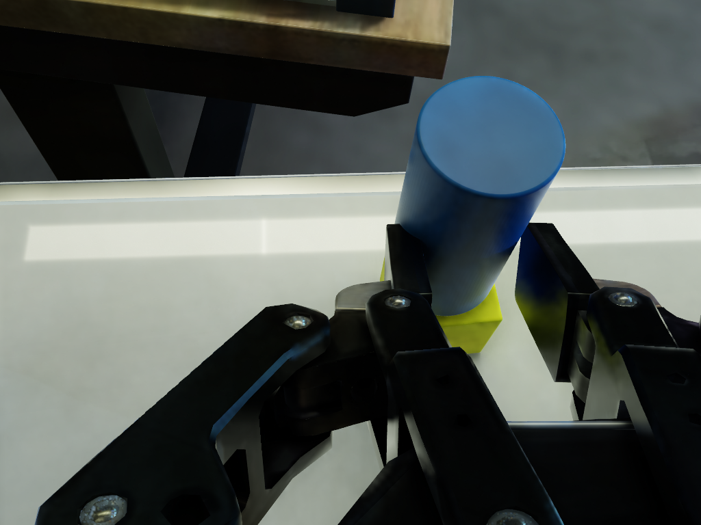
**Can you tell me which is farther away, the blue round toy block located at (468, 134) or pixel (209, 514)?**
The blue round toy block located at (468, 134)

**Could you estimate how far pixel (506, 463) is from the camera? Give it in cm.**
8.1 cm

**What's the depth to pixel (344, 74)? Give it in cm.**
48.8 cm

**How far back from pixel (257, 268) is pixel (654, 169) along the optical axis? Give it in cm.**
8.9 cm

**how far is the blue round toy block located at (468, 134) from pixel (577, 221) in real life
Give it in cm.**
11.2 cm

